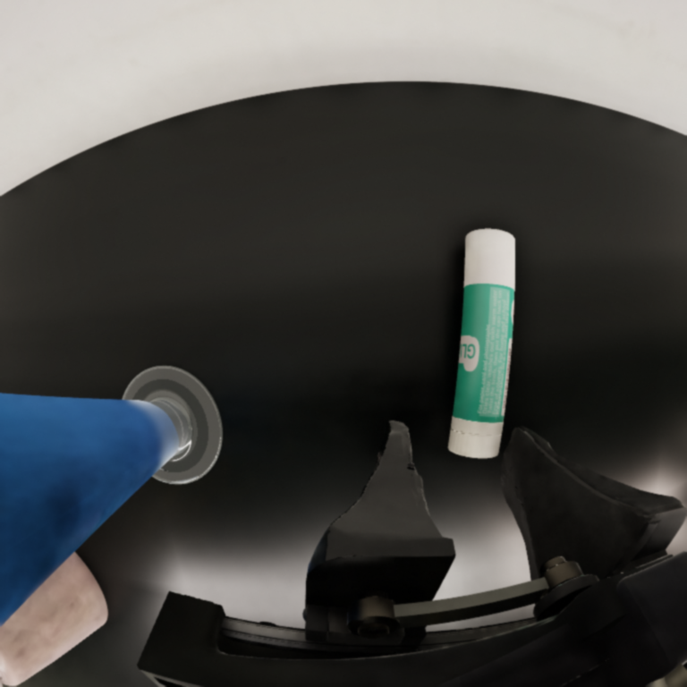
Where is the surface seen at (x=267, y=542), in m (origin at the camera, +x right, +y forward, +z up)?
(-0.032, 0.129, -0.084)

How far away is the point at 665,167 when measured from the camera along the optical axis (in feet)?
0.428

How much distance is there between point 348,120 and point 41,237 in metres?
0.173

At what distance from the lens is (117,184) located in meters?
0.135

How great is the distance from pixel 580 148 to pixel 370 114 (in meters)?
0.110

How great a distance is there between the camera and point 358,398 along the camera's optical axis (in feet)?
0.428

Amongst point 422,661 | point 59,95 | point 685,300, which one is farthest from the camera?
point 685,300

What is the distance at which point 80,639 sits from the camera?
10.3 cm

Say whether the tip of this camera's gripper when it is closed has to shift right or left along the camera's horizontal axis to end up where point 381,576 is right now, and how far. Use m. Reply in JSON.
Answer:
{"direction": "left", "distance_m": 0.035}

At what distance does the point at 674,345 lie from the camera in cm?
12.8

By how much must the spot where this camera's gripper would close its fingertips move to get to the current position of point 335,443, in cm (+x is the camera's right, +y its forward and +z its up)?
(-4.4, 1.1, -0.1)

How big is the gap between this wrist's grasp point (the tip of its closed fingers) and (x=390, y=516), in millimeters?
68

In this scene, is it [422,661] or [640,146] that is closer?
[422,661]

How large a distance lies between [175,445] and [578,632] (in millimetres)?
127

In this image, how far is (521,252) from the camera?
0.429 feet

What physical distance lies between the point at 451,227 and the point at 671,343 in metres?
0.138

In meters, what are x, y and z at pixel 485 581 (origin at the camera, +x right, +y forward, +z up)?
(0.066, 0.127, -0.110)

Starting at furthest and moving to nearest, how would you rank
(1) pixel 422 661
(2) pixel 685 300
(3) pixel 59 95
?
(2) pixel 685 300, (3) pixel 59 95, (1) pixel 422 661

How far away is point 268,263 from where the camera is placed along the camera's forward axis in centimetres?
13.3

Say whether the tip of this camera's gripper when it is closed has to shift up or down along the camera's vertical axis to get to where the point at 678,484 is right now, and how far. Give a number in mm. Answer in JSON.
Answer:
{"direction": "down", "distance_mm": 45}

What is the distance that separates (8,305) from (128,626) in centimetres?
19.9

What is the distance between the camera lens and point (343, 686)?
3.1 cm

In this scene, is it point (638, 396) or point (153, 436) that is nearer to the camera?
point (153, 436)

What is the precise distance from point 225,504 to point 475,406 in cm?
10.6

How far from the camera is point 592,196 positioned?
13.1 cm

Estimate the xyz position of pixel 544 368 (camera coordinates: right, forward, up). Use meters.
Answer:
(0.084, 0.129, -0.011)
